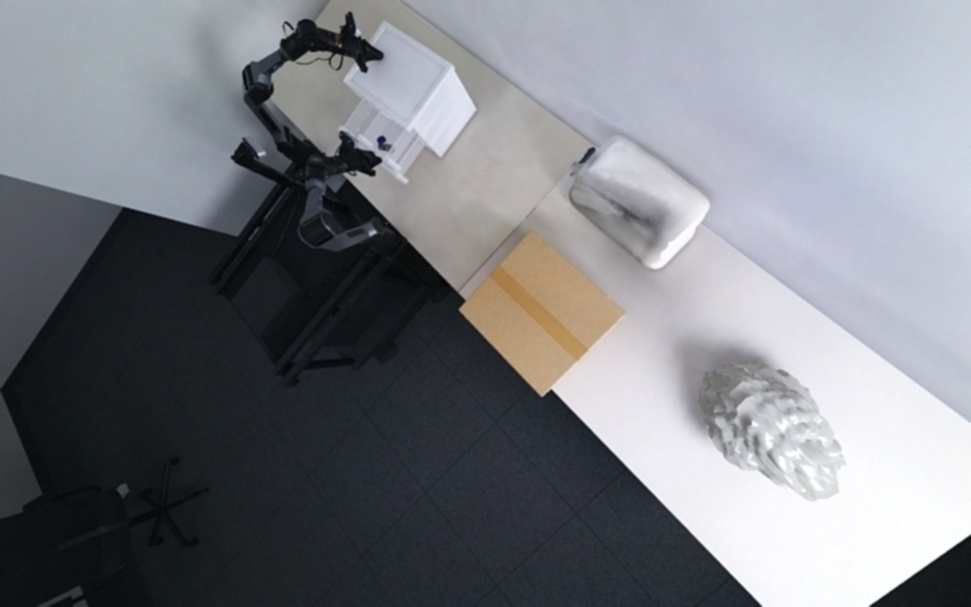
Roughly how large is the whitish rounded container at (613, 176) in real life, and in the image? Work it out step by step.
Actual size: about 37.5 cm
Edge pixels: (581, 155), (688, 241)
Apparent size = sqrt((688 - 581)^2 + (241 - 155)^2) = 137 px
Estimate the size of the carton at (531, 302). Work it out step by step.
Actual size: about 35.9 cm
Edge pixels: (496, 267), (584, 355)
Apparent size = sqrt((584 - 496)^2 + (355 - 267)^2) = 124 px
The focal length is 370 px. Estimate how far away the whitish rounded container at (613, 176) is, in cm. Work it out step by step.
Depth = focal length * actual size / apparent size = 370 * 37.5 / 137 = 101.3 cm
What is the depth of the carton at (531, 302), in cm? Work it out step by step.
Depth = focal length * actual size / apparent size = 370 * 35.9 / 124 = 107.1 cm
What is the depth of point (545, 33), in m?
0.915
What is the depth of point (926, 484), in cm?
92.3
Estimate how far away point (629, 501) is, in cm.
180.1
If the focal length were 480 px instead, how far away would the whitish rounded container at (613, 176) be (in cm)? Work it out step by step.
Depth = focal length * actual size / apparent size = 480 * 37.5 / 137 = 131.4 cm
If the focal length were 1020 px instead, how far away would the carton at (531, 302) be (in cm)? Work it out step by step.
Depth = focal length * actual size / apparent size = 1020 * 35.9 / 124 = 295.3 cm
